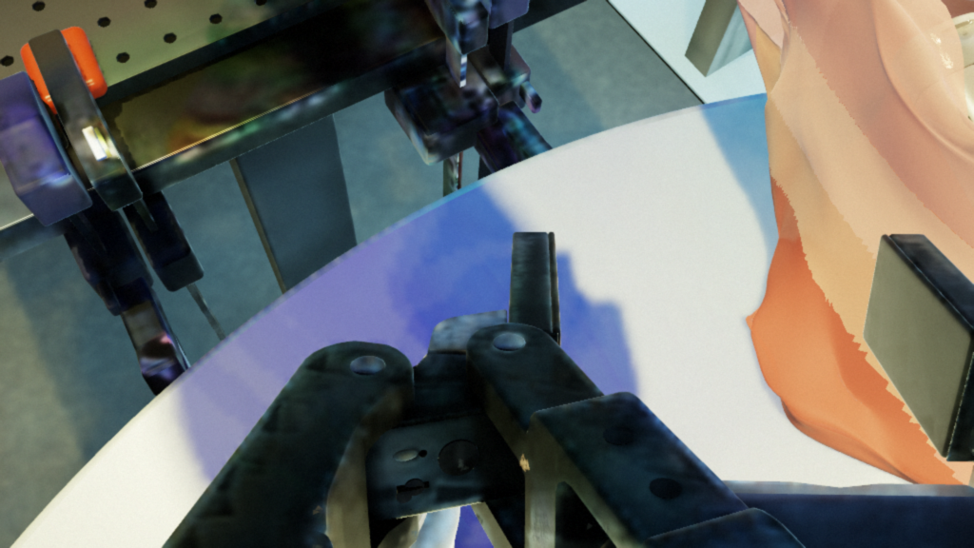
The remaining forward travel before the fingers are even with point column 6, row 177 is 26.9 cm.
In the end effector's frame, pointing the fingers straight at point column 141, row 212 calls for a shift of 22.1 cm to the left and 9.7 cm down.
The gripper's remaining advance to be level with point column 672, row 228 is 19.3 cm.
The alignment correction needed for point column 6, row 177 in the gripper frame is 28.6 cm to the left and 8.0 cm down.
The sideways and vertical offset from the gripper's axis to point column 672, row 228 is 2.7 cm to the right and 7.1 cm down.
